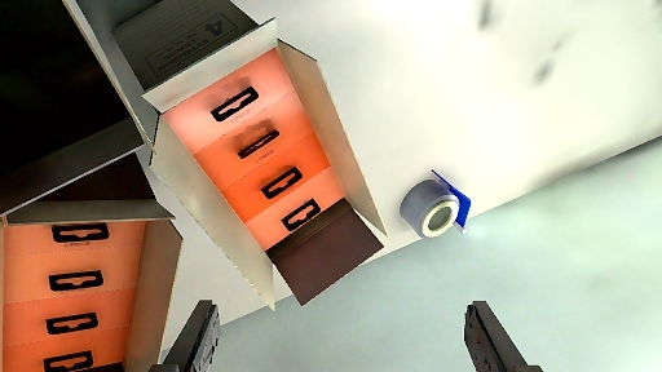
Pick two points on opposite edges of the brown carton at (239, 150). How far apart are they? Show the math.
Physical size ≈ 15.0 cm
Edges: (162, 182), (338, 110)
Size in pixels = √((338 − 162)² + (182 − 110)²) = 190 px
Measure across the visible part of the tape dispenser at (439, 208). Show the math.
Physical size ≈ 10.9 cm
Edges: (416, 233), (459, 189)
Size in pixels = √((459 − 416)² + (233 − 189)²) = 62 px
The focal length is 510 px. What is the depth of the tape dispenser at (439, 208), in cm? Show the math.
Distance from the camera = focal length × physical size ÷ size in pixels = 510 × 10.9 ÷ 62 = 89.7 cm
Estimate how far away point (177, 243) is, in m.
0.409
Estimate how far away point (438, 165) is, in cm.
93.3
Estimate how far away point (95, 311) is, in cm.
48.6
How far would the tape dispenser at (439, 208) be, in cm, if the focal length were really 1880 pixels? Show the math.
Distance from the camera = focal length × physical size ÷ size in pixels = 1880 × 10.9 ÷ 62 = 330.5 cm
